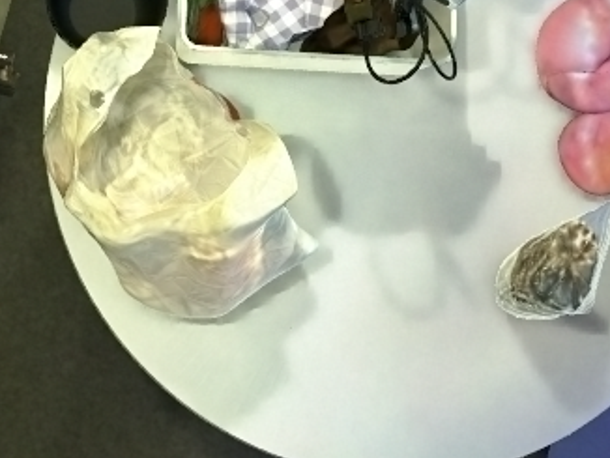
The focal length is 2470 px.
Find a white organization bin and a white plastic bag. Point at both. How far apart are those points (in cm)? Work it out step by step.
White organization bin: at (219, 55), depth ≈ 337.9 cm
White plastic bag: at (229, 234), depth ≈ 314.5 cm
Offset across the image ≈ 23.1 cm
Depth offset = 337.9 - 314.5 = 23.4 cm
Distance = √(offset across the image² + depth offset²) = √(23.1² + 23.4²) = 32.9 cm
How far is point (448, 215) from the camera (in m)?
3.502
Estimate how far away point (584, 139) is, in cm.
355.2
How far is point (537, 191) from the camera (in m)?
3.544
